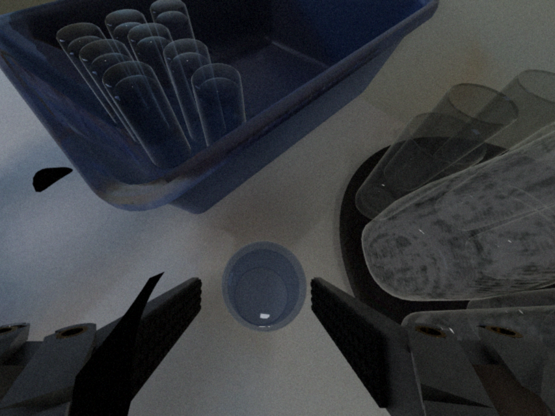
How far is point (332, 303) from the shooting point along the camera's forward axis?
0.094 metres

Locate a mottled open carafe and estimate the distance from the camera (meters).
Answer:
[426, 247], 0.165 meters

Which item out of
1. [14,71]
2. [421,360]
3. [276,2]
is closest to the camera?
[421,360]

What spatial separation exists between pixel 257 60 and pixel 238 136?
0.416 metres

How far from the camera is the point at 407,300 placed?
0.236m

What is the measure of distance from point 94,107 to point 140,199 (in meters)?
0.335

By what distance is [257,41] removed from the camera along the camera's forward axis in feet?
1.566

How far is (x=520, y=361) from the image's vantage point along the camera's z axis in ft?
0.148

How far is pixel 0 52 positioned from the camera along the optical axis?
6.88 inches

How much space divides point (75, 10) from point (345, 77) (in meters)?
0.385

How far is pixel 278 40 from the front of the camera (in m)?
0.479

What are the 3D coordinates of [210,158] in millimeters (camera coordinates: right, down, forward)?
(-50, -36, 138)

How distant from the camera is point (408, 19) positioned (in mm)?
265

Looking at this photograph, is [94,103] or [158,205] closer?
[158,205]

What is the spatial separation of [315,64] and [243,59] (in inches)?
6.52

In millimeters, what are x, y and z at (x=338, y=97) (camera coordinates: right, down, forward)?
(89, -169, 308)

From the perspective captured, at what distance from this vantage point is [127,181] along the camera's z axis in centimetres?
14.5

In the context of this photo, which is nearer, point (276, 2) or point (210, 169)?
point (210, 169)
